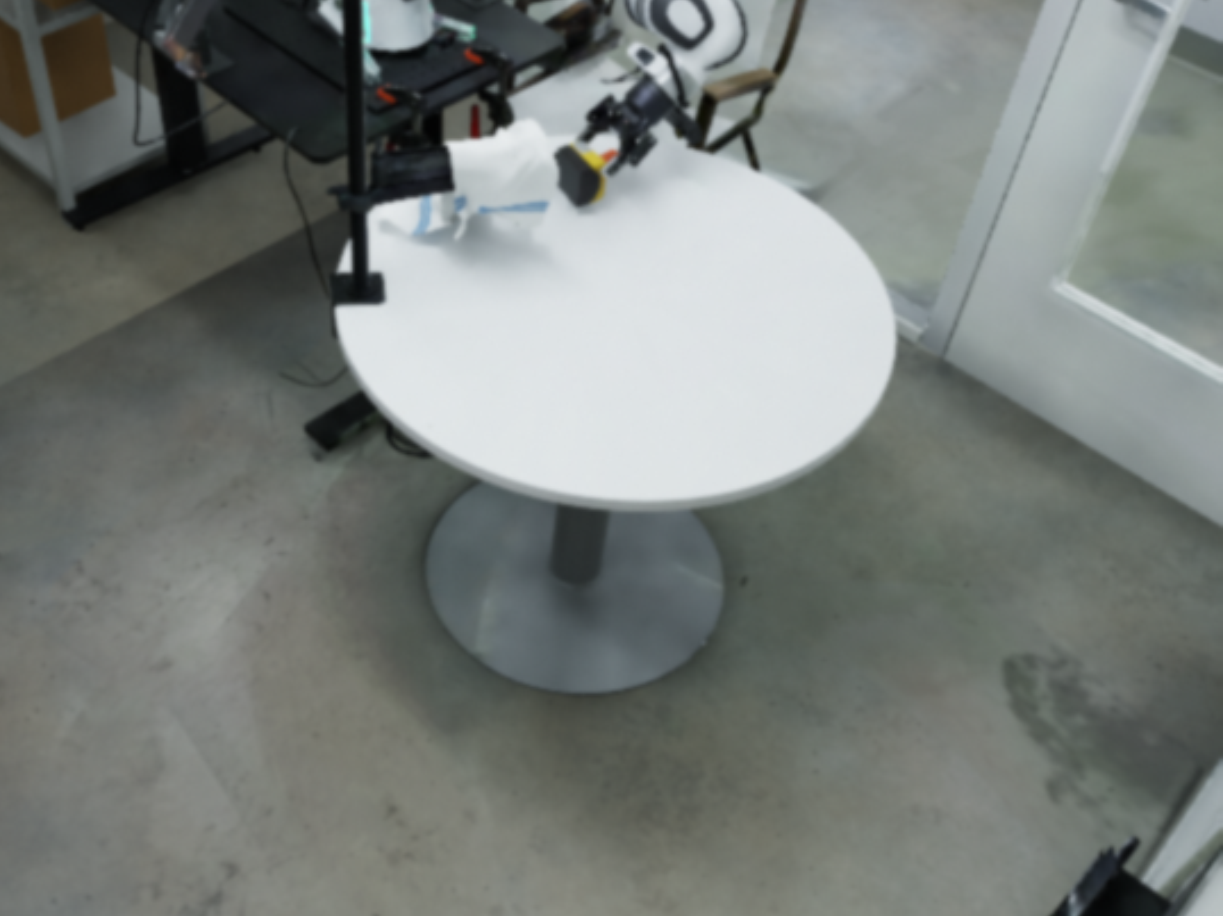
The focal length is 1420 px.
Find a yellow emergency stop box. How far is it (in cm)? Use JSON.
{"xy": [580, 182], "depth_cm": 236.1}
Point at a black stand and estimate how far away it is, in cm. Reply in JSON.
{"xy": [348, 10], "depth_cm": 188.5}
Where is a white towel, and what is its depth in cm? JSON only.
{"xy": [494, 167], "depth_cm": 211.9}
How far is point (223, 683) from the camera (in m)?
2.580
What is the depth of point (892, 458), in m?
3.058
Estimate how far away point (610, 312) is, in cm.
224.7
